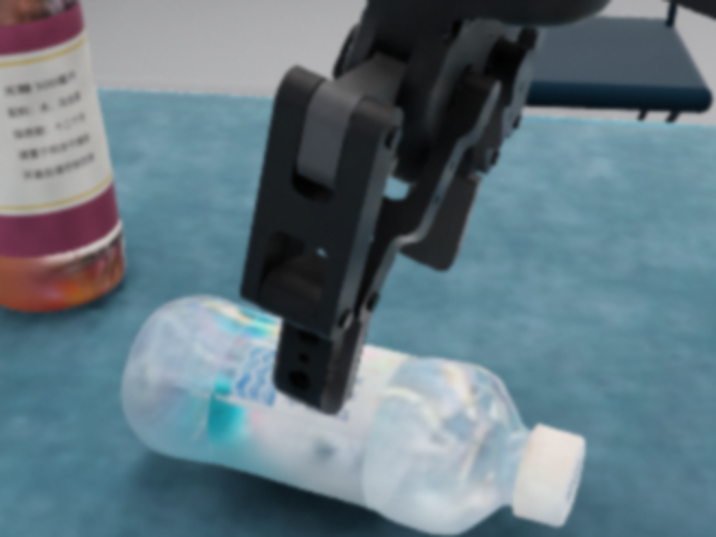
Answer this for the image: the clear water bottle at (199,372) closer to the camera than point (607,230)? Yes.
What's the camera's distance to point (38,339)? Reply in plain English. Roughly 0.445 metres.
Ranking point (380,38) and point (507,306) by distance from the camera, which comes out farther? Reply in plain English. Point (507,306), I'd say.
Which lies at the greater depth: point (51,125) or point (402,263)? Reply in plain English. It would be point (402,263).
